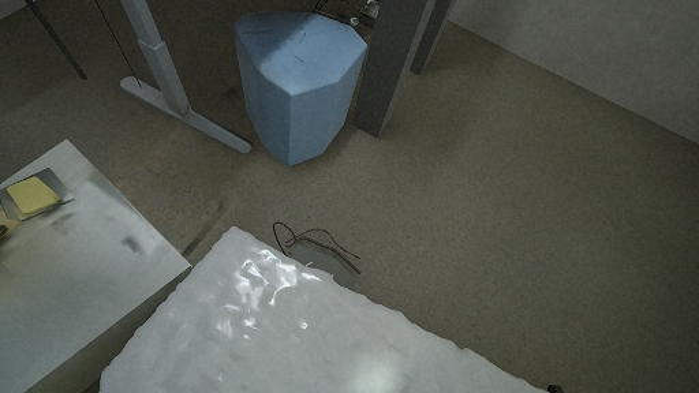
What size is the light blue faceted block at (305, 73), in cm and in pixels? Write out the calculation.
Real size ~ 54.4 cm
Edge pixels: (295, 12), (319, 155)
Size in pixels = sqrt((319 - 295)**2 + (155 - 12)**2) = 145 px
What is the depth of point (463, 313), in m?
1.282
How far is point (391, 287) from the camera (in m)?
1.286
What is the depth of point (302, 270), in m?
0.960
